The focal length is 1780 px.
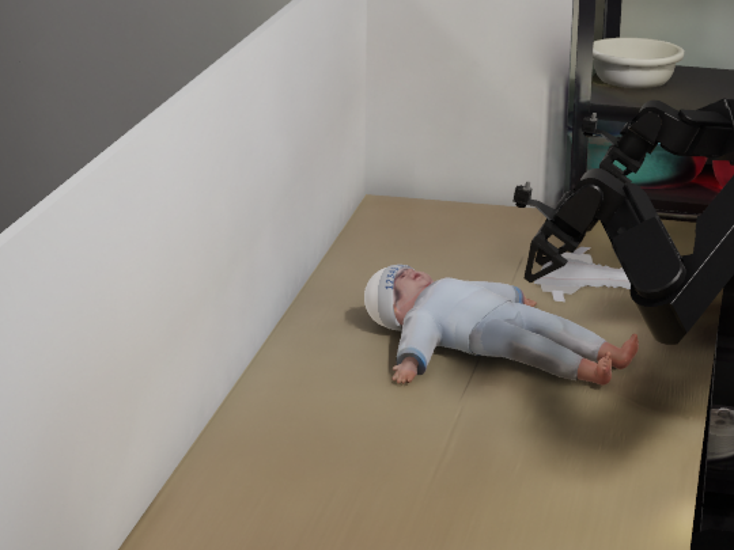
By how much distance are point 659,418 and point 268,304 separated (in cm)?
77.3

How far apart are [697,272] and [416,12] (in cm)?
146.0

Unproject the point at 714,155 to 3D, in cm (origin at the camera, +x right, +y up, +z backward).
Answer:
(66.8, 23.0, -342.0)

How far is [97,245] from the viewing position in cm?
237.9

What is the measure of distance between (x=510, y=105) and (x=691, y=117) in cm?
71.4

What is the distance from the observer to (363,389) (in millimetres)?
3086

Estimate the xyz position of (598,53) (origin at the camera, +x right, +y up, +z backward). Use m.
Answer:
(0.523, 0.500, -4.016)

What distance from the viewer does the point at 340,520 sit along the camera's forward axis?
264.1 centimetres

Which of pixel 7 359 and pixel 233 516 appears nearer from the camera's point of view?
pixel 7 359

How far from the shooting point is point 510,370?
3.169 m

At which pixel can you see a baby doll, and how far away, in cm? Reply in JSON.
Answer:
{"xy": [530, 332], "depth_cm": 316.3}

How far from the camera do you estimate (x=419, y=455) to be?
284.6 centimetres

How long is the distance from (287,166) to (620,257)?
85.7 centimetres

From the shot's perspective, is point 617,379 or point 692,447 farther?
point 617,379

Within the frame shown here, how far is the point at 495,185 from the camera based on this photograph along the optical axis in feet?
13.221

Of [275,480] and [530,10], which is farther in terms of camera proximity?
[530,10]

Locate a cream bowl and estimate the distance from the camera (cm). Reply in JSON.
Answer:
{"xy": [646, 55], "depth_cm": 415.8}

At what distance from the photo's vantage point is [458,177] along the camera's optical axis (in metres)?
4.044

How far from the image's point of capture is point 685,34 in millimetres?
4263
